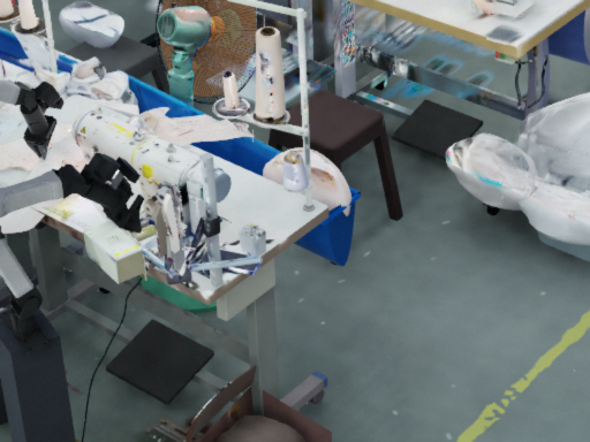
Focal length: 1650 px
> which one closer to camera, the spot at (141, 73) or the blue bin at pixel (332, 243)?
The blue bin at pixel (332, 243).
> What's the camera depth reading for the tall thread cone at pixel (269, 59)? Roughly is fine. Don't use digits.
Fifteen feet.
> What distance is the spot at (182, 180) from the camera at? Roughly is fine. Don't use digits.
Fifteen feet.
